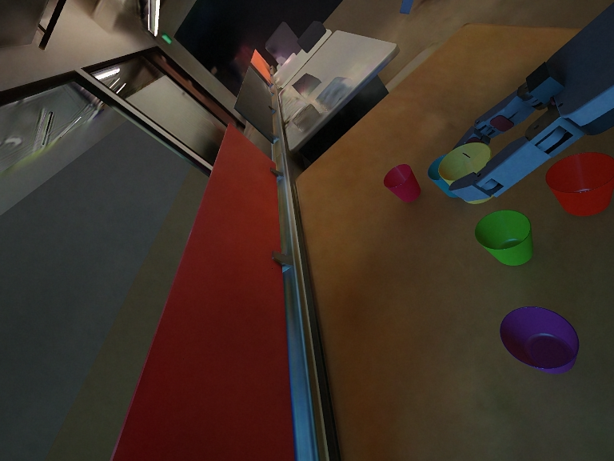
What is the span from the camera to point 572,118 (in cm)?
27.5

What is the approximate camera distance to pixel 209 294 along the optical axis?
566mm

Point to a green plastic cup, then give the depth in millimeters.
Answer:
[518,245], 410 millimeters

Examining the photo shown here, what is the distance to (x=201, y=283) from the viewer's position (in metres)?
0.568

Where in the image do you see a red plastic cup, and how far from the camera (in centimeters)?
(585, 182), 44.6 centimeters

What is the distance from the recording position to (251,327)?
599 millimetres

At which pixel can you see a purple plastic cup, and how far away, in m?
(548, 347), 0.387 m

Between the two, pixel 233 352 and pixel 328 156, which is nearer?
pixel 233 352

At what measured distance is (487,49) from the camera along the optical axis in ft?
2.754

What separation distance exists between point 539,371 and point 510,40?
0.918 meters

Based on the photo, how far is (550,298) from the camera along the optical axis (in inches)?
16.35

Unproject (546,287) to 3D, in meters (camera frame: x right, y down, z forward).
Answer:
(0.389, 0.093, 0.425)

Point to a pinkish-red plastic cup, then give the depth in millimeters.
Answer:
[403,186], 668 millimeters

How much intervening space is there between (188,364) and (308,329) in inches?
12.70

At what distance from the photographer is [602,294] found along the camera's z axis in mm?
378

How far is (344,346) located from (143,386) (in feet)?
1.360

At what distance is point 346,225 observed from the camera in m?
0.864

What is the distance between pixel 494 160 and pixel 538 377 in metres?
0.319

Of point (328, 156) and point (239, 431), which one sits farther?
point (328, 156)

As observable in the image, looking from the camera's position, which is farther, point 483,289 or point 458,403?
point 483,289

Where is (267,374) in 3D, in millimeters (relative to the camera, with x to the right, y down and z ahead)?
(-84, 304, 555)
